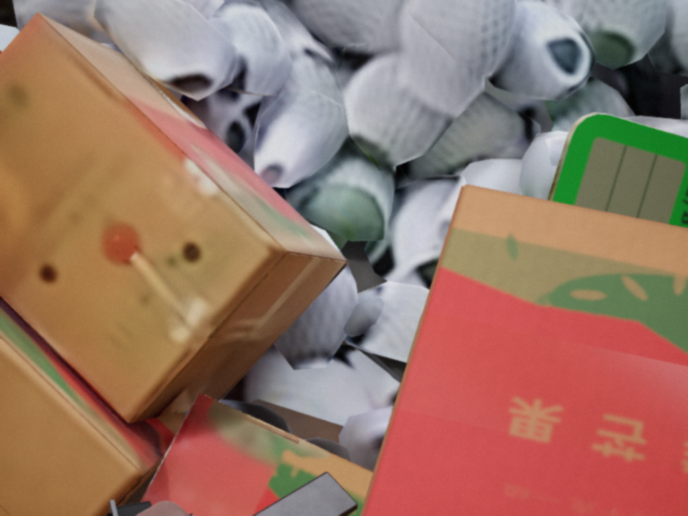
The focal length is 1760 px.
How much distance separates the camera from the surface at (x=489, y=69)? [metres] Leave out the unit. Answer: 1.85
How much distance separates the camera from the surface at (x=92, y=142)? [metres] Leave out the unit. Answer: 1.51
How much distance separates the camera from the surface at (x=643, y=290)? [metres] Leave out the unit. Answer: 0.78
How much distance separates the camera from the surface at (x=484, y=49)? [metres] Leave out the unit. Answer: 1.84
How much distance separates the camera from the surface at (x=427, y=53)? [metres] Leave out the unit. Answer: 1.87
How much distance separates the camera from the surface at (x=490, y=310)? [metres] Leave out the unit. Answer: 0.77
